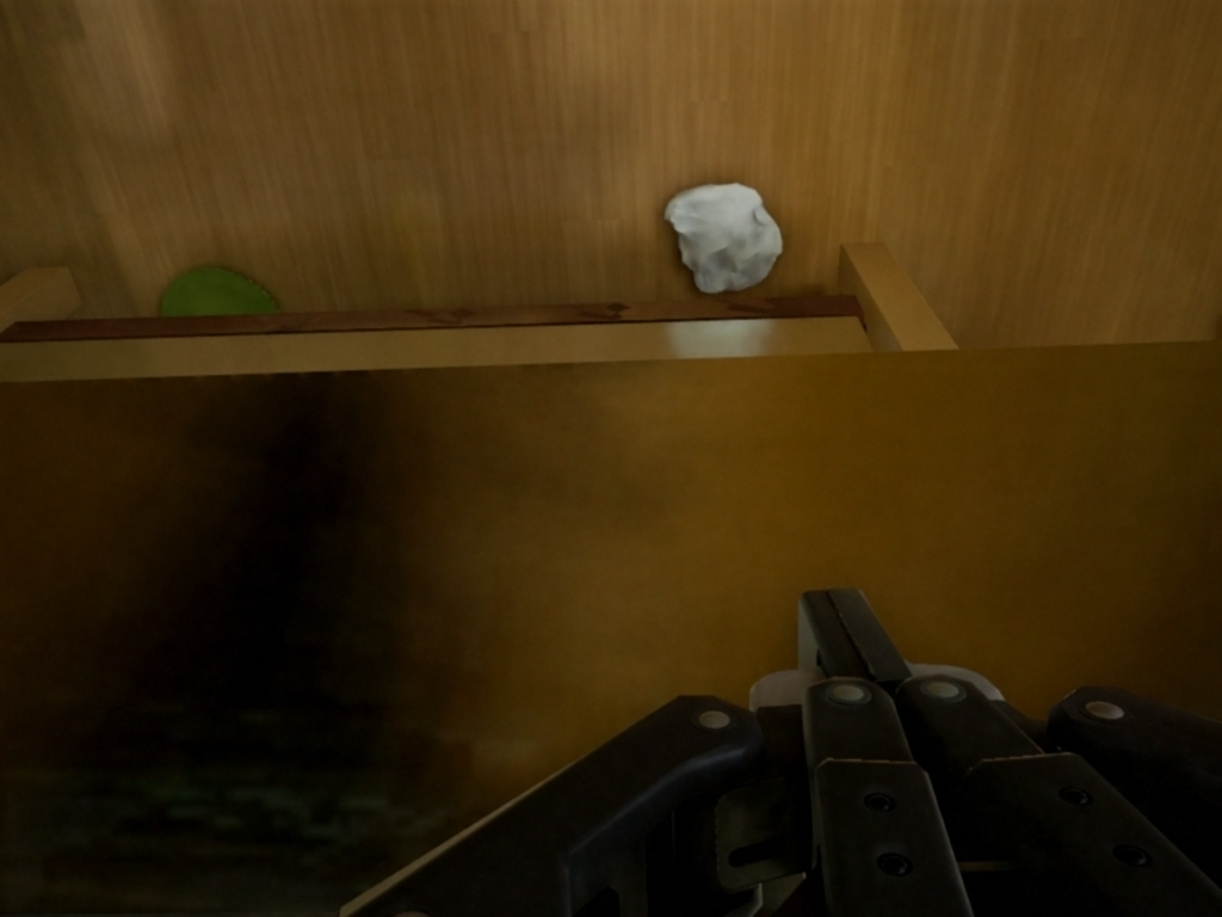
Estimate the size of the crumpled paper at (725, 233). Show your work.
Physical size ≈ 11.5 cm
Endpoints: (705, 185), (748, 286)
Size in the image = sqrt((748 - 705)^2 + (286 - 185)^2) = 110 px
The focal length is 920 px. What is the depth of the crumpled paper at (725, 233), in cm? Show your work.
Distance from the camera = focal length * physical size / size in the image = 920 * 11.5 / 110 = 96.2 cm
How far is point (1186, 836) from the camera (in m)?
0.113
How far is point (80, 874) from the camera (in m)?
0.145
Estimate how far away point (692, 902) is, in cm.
11.7
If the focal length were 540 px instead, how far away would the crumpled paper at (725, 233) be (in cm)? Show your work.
Distance from the camera = focal length * physical size / size in the image = 540 * 11.5 / 110 = 56.5 cm
